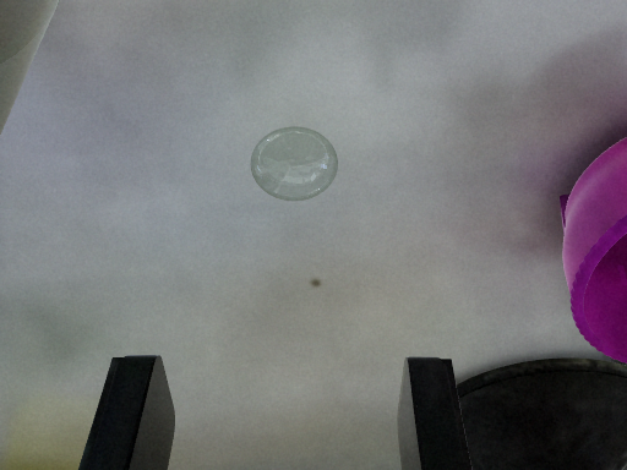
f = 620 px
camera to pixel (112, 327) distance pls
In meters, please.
0.201 meters
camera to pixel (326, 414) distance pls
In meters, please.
0.230 meters
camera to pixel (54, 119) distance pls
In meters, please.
0.151 meters
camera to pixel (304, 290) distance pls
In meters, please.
0.187 meters
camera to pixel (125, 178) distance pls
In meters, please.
0.162 meters
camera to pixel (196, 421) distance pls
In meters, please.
0.235 meters
